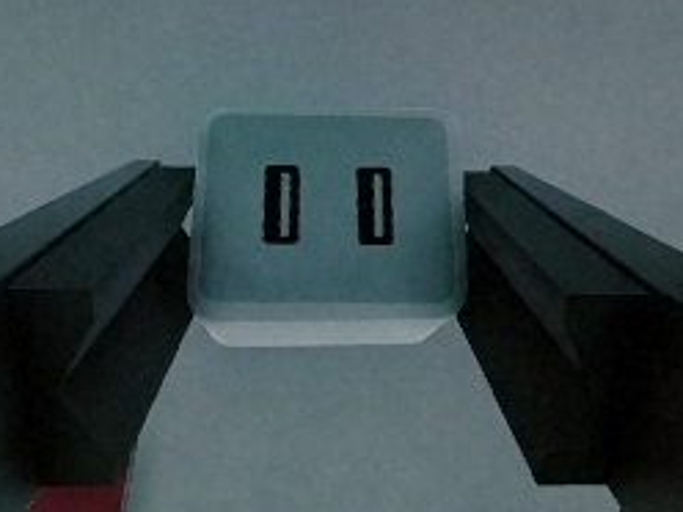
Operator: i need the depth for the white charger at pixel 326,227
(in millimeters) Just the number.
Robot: 92
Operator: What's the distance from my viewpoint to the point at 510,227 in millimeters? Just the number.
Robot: 75
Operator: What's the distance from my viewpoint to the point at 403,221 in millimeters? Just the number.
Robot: 93
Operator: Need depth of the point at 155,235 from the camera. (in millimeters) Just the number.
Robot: 75
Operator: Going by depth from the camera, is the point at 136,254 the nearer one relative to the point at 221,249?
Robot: Yes.
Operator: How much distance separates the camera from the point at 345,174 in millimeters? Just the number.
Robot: 94
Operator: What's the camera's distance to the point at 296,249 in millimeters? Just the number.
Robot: 90
